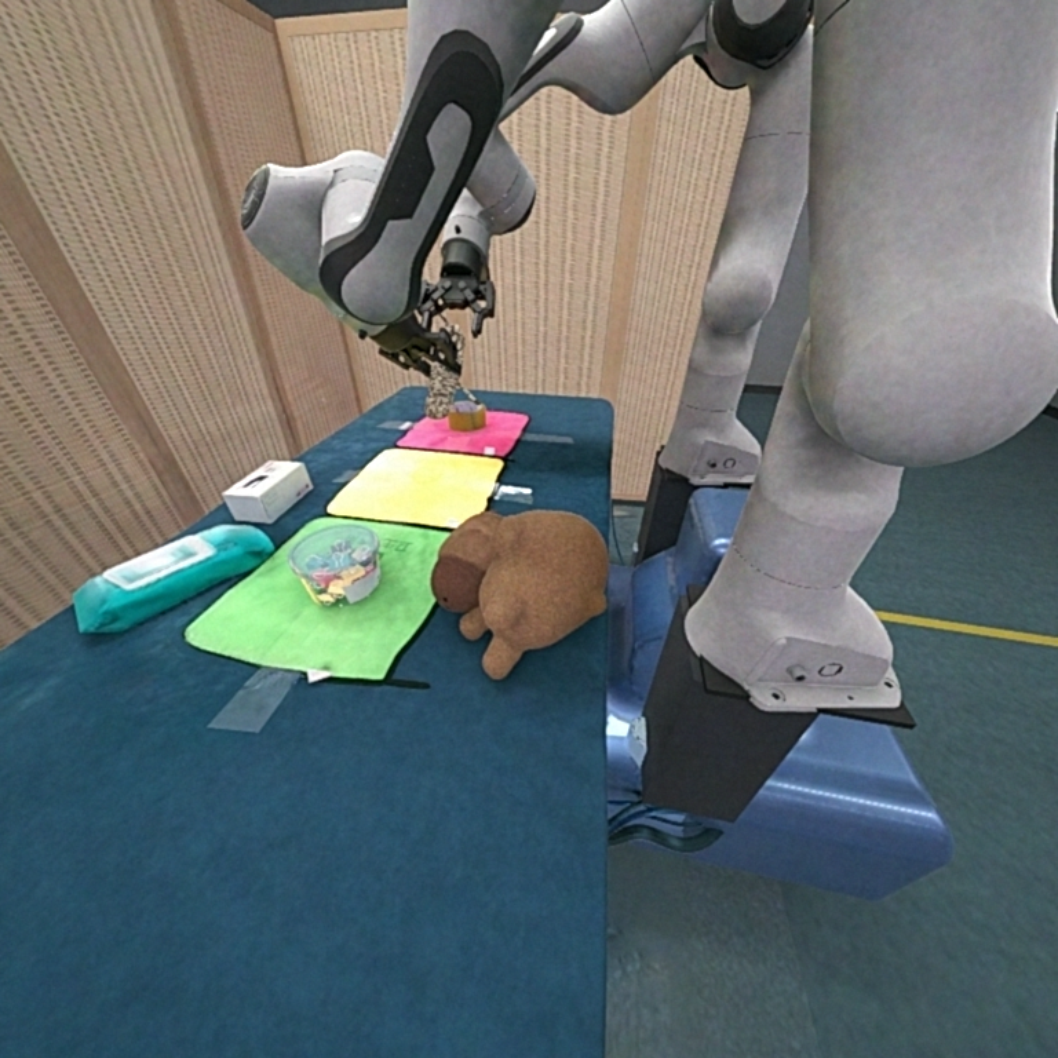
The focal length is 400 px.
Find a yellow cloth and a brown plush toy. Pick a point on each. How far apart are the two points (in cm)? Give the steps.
Yellow cloth: pixel (390, 484), depth ≈ 80.3 cm
Brown plush toy: pixel (517, 598), depth ≈ 40.2 cm
Gap in the image plane ≈ 31.1 cm
Depth gap = 80.3 - 40.2 = 40.1 cm
Total distance = √(gap in the image plane² + depth gap²) = √(31.1² + 40.1²) = 50.7 cm
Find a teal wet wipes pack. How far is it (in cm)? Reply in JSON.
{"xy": [174, 575], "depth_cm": 52.8}
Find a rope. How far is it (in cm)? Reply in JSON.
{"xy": [434, 407], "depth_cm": 69.4}
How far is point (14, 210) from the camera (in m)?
0.692
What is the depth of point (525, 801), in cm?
35.0
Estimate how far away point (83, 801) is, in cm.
34.6
